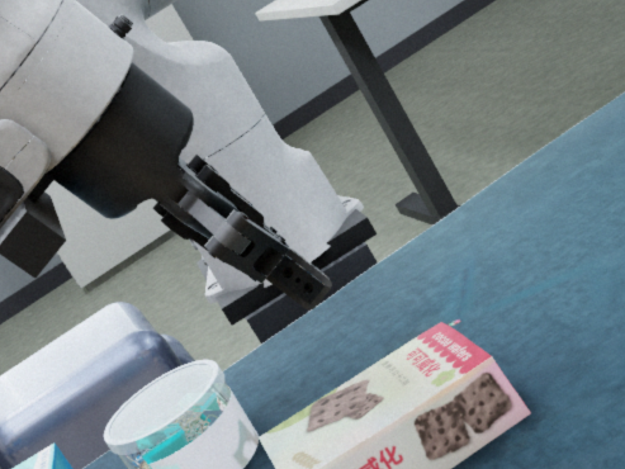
Point (349, 244) sits 4.0ft from the camera.
The distance between the camera and point (289, 180) comes out to 3.9ft.
Judging by eye, point (33, 44) is 1.9ft from the camera.
The distance of point (57, 377) from point (349, 244) is about 1.1ft.
The camera sees point (57, 377) at a depth of 4.1ft.
The direct distance between point (227, 169) and point (337, 204) works out to 0.4ft.
The camera sees point (227, 169) at a depth of 3.9ft.
In camera coordinates, point (337, 204) has a depth of 4.1ft.
